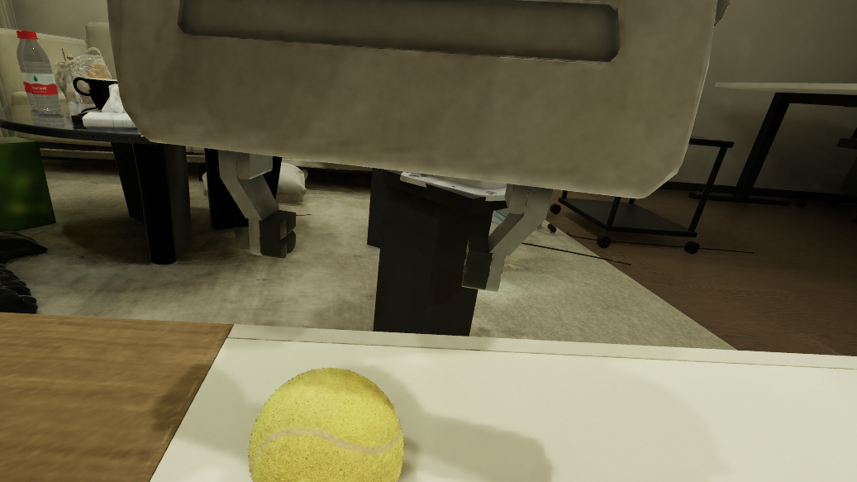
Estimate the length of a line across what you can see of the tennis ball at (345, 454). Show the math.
Physical size: about 6.1 cm
Edge pixels: (249, 441), (403, 462)
Size in the image = sqrt((403 - 249)^2 + (462 - 441)^2) = 155 px
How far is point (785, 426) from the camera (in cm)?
26.0
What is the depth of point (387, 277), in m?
0.808
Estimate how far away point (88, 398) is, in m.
0.235
